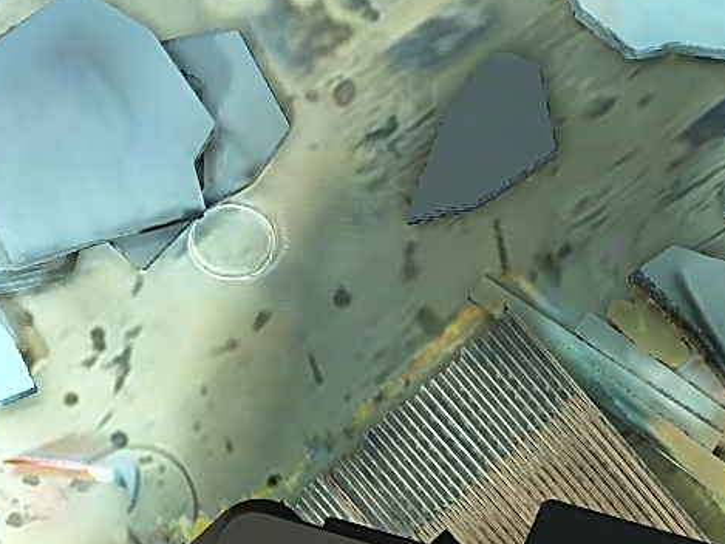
> Does the flat strip at column 690, row 439 lie beyond 0.9 meters of the camera?
A: Yes B: No
A: Yes
> So how far away from us is the spot at pixel column 640, row 6 in this picture?
A: 1.62 meters B: 2.31 meters
B: 2.31 meters
> what is distance of the spot at pixel column 153, row 39 to the camera
A: 1.41 meters B: 2.25 meters
B: 2.25 meters
> Give me the range from the camera to the spot at pixel column 47, row 360.
A: 1.50 meters B: 2.23 meters
B: 2.23 meters
> Report the depth value at the spot at pixel column 166, row 504.
A: 1.08 meters B: 2.20 meters
B: 2.20 meters
> The spot at pixel column 365, row 478 is how far from the camera?
A: 3.45 meters B: 0.89 meters C: 1.40 meters D: 2.19 meters
D: 2.19 meters
> quick q: the spot at pixel column 309, row 385 under 2.9 meters from the cam?
A: No B: Yes
B: Yes
> The spot at pixel column 704, row 138 is how far from the camera?
A: 2.30 meters B: 1.06 meters
A: 2.30 meters
